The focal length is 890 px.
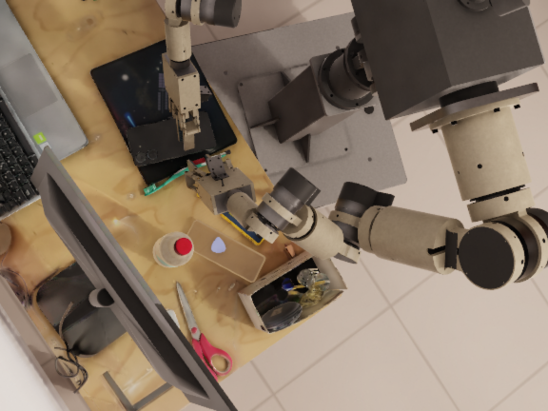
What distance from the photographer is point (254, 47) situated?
2.372 metres

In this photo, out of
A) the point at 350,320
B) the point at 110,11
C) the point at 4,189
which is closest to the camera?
the point at 4,189

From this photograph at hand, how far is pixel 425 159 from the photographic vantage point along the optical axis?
2805mm

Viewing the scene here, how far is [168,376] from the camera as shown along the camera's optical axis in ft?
5.090

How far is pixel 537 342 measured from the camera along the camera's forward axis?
2.841 metres

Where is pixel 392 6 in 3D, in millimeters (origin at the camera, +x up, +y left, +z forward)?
(338, -201, 1513)

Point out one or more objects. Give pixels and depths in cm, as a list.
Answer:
- black monitor (94,322): 171.7 cm
- cardboard box (244,295): 177.8 cm
- laptop (22,63): 174.1 cm
- clear case lid (232,262): 182.9 cm

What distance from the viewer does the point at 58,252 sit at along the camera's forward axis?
68.42 inches

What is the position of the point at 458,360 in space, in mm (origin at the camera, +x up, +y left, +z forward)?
(-477, -568, 2760)

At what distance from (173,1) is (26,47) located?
0.427 metres

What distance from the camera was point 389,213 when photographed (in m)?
1.572

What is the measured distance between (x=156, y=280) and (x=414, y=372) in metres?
1.198

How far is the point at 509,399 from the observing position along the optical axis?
2.793 metres

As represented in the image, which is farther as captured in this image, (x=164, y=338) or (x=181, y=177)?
(x=181, y=177)

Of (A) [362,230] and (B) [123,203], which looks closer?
(A) [362,230]

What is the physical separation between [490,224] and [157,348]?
58.5cm

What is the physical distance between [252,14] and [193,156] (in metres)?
1.000

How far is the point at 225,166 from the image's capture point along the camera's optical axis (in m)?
1.683
